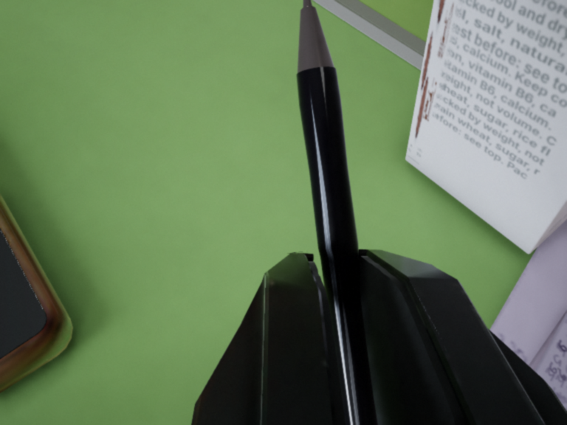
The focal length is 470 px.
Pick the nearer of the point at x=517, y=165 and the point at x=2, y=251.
The point at x=517, y=165
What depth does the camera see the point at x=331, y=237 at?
89 millimetres
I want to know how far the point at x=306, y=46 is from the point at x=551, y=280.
159 millimetres
